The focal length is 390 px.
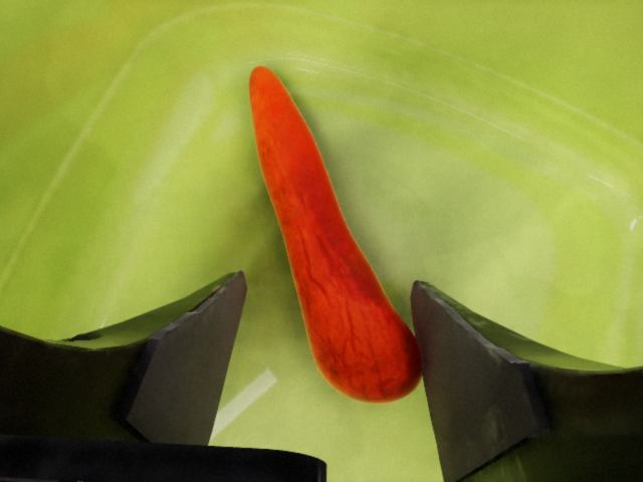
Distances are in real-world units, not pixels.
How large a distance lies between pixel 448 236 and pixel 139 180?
136 millimetres

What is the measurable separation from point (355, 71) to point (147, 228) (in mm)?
115

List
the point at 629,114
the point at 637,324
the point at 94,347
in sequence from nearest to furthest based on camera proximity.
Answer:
the point at 94,347, the point at 629,114, the point at 637,324

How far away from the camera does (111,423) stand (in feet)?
0.224

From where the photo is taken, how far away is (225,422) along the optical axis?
15.9 centimetres

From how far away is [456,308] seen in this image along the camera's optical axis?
114 mm

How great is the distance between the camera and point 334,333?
0.135 metres

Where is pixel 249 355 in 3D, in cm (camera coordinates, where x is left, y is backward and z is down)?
(3.0, -16.2, 4.8)

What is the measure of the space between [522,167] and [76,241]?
19.4cm

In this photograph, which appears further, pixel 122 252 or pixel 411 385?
pixel 122 252

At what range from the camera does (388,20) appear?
0.152 meters

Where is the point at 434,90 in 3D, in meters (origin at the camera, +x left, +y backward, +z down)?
(-0.052, -0.177, -0.069)

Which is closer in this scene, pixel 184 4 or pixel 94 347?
pixel 94 347

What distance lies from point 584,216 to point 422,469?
139mm

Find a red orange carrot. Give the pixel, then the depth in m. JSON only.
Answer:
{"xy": [337, 286], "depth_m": 0.138}

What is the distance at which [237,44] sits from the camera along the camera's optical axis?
6.47 inches

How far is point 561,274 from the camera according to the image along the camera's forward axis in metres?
0.181

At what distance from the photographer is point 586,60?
144mm
